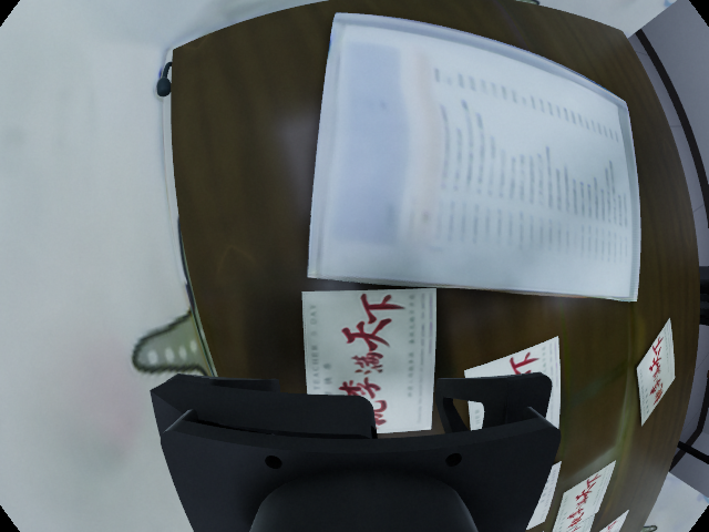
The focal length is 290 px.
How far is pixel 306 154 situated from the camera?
0.193 m

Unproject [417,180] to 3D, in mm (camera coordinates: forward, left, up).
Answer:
(187, -42, 57)

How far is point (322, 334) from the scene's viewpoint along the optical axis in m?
0.193

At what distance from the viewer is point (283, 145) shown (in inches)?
7.57

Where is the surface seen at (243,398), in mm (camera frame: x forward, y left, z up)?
(77, 33, -39)

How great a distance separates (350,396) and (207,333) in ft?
0.506

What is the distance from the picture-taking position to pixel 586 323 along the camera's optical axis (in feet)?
0.660

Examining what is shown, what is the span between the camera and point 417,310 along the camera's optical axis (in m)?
0.194

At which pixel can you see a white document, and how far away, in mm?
(461, 207), 192 mm

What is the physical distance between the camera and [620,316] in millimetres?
203

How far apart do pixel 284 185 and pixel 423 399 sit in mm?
181

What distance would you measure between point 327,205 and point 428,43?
16.6 cm

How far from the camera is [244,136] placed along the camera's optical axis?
0.628 feet

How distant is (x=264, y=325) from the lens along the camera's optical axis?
0.193 meters

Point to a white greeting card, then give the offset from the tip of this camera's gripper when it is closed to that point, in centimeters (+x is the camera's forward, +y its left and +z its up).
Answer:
[396,325], offset (3.9, -2.6, 3.1)
